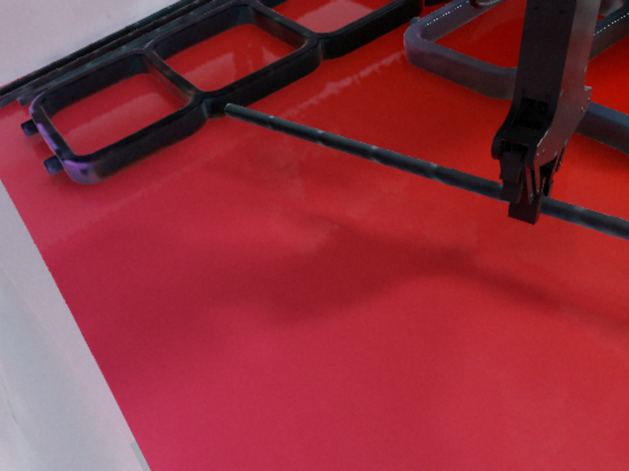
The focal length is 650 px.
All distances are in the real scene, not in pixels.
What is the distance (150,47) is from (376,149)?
0.369 m

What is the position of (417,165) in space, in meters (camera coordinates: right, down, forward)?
(0.072, -0.049, 0.462)

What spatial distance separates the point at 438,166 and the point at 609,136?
0.145 meters

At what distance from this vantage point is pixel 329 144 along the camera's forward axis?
50.1 cm

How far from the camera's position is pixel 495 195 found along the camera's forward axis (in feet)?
1.422

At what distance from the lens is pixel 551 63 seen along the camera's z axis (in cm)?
34.9

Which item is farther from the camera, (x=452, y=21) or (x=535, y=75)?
(x=452, y=21)

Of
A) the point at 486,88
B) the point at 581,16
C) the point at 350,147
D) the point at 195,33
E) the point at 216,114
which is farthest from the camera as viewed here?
the point at 195,33

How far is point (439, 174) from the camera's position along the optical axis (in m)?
0.453

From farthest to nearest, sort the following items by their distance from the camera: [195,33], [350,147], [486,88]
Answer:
[195,33] → [486,88] → [350,147]

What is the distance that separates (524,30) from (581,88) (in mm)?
63

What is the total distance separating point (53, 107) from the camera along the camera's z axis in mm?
698

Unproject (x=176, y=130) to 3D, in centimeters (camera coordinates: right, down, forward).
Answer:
(-13.1, -10.0, 60.9)

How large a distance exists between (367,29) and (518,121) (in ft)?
1.128

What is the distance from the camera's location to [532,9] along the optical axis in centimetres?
34.0

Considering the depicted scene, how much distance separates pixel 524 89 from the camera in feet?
1.198

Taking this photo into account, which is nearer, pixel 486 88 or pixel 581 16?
pixel 581 16

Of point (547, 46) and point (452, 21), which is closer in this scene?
point (547, 46)

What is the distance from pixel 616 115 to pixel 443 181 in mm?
151

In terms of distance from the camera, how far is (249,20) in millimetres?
773

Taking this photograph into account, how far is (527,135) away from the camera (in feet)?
1.188

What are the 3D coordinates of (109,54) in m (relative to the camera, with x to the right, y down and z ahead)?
(-0.245, -0.217, 0.766)

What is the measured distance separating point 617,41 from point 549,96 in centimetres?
30.6
